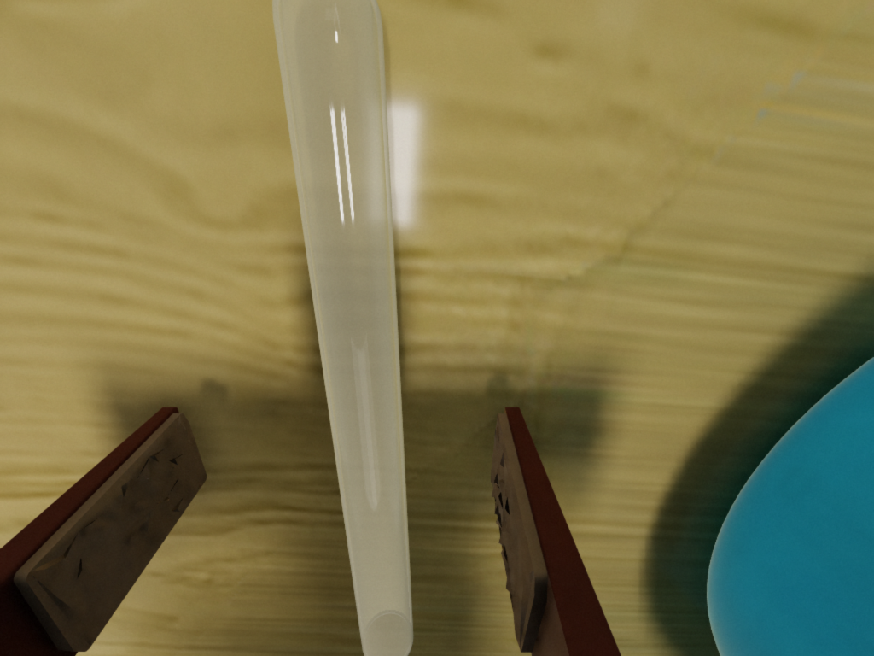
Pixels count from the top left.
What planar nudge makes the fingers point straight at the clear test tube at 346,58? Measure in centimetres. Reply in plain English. Aligning the claw with the clear test tube at 346,58 in the gripper frame takes 0.8cm right and 8.3cm up.
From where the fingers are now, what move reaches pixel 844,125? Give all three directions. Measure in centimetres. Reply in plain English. Relative to the jaws and in their own frame, pixel 844,125 is 12.1cm right, 7.4cm up and 2.9cm forward.
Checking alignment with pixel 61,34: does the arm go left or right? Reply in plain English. For alignment with pixel 61,34, the direction of travel is left.
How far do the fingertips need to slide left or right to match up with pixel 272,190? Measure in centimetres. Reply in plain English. The horizontal offset in the image from the tool tip to pixel 272,190 is 1.6cm left.
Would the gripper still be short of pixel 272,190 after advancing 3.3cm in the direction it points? nope
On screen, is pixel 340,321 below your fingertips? Nope.
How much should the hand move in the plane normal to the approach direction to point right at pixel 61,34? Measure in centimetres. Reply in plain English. The in-plane displacement from the gripper axis to pixel 61,34 amounts to 5.3cm left and 8.9cm up.
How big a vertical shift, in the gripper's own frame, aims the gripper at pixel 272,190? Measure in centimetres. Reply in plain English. Aligning the fingers with pixel 272,190, as seen in the wrist camera, takes a vertical move of 6.0cm up.
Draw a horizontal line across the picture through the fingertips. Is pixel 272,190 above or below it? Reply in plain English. Pixel 272,190 appears above the fingertips in the picture.
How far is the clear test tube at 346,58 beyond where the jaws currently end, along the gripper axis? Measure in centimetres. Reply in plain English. Depth-wise, along the approach, the clear test tube at 346,58 lies in front of the fingers by 0.5cm.
